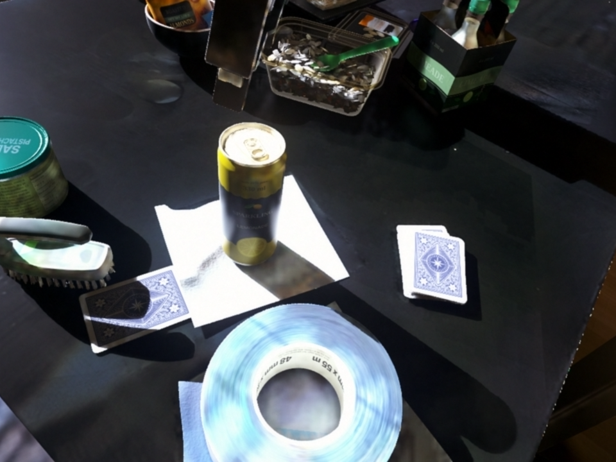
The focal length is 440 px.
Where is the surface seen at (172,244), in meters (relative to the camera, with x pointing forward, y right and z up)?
(0.464, -0.140, -0.014)

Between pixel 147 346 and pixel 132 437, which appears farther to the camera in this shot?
pixel 147 346

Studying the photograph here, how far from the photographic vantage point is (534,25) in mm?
972

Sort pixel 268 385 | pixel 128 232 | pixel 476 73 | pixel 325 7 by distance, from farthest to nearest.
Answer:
pixel 325 7, pixel 476 73, pixel 128 232, pixel 268 385

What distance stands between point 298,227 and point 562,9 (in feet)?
3.349

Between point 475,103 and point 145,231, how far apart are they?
1.846 feet

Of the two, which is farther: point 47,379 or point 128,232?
point 128,232

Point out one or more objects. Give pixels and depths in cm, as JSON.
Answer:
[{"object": "teal lidded jar", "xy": [33, 198], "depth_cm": 44.7}, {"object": "single card", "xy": [116, 325], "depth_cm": 40.1}, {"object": "paper napkin", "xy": [199, 246], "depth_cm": 46.3}, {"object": "tall drink can", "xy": [246, 152], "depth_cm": 36.0}]

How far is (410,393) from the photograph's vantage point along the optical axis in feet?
1.291

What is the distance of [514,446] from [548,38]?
2.987 ft

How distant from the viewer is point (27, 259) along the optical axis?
0.403m

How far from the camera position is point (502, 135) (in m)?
0.675

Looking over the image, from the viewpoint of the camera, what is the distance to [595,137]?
70.8 cm

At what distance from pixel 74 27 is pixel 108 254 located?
0.478 metres

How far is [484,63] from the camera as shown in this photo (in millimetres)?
647

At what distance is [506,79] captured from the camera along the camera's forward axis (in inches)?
31.19

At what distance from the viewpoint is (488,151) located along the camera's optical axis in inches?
25.28

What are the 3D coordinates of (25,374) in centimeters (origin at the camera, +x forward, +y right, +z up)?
(36.9, -22.8, -11.6)
